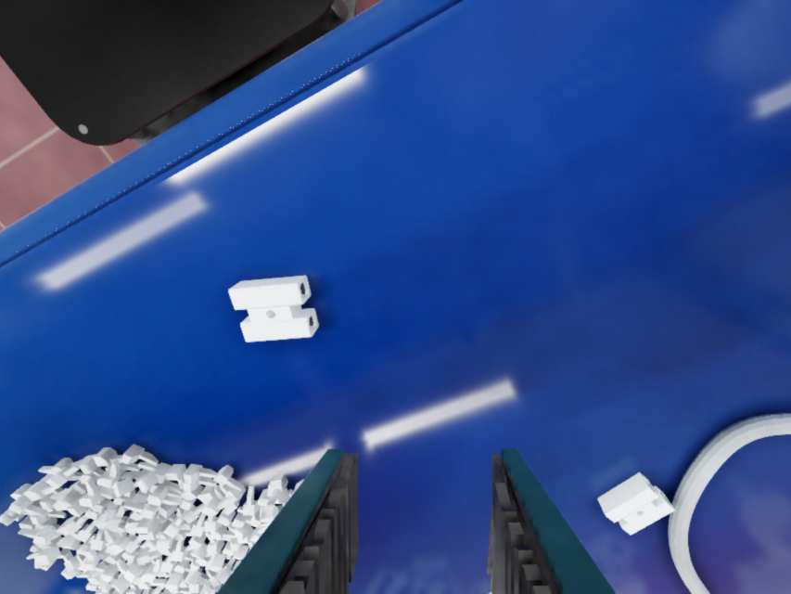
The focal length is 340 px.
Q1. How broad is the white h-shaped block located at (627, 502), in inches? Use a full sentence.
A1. The width of the white h-shaped block located at (627, 502) is 0.9 in.

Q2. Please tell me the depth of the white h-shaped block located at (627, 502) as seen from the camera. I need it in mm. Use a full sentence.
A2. The estimated depth of the white h-shaped block located at (627, 502) from the camera is 130 mm.

